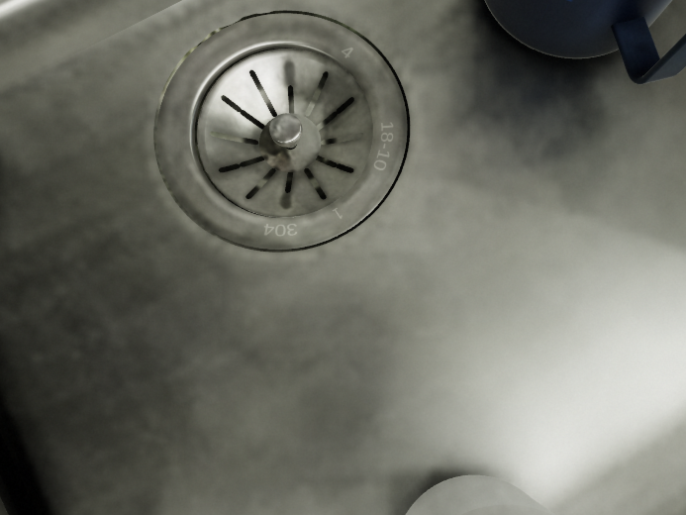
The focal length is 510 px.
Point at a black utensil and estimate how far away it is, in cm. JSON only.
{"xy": [24, 511], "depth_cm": 19.8}
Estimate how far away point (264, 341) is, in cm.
21.9
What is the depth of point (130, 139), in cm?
23.4
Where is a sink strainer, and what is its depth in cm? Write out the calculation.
Position in the image: (325, 115)
Endpoints: (196, 133), (372, 133)
Size in pixels = 372 - 196 = 176 px
Real size ≈ 8.2 cm
Distance from the camera = focal length · real size / size in pixels = 510 · 8.2 / 176 = 23.8 cm
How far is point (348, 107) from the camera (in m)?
0.248
